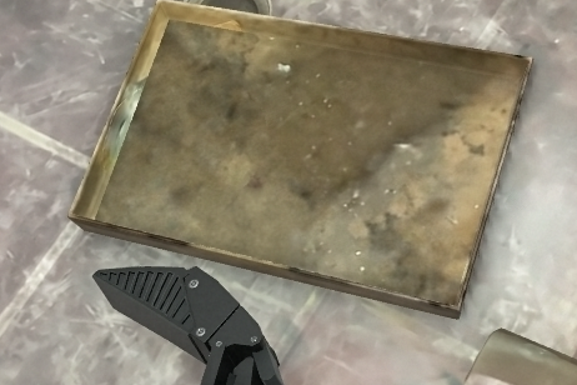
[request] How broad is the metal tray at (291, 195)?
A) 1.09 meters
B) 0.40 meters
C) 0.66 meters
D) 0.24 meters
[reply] D
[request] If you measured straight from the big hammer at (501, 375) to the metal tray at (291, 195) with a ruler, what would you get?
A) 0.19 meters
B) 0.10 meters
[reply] A
